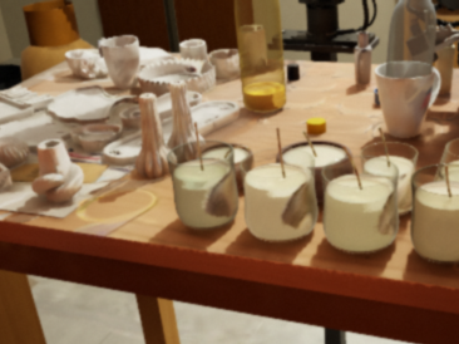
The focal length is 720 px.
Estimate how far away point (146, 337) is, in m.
1.74
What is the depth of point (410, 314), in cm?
77.2
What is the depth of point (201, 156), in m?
0.79
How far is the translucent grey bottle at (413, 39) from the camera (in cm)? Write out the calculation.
Physical size: about 6.0 cm
Edges: (388, 37), (435, 41)
Size in the image = sqrt((435 - 388)^2 + (41 - 37)^2) = 47 px
Depth = focal length * physical size / size in the image = 720 * 6.0 / 47 = 91.9 cm
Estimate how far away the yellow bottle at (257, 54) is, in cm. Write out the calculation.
Physical size: about 6.6 cm
Edges: (239, 56), (283, 53)
Size in the image = sqrt((283 - 239)^2 + (56 - 53)^2) = 44 px
Depth = focal length * physical size / size in the image = 720 * 6.6 / 44 = 108.0 cm
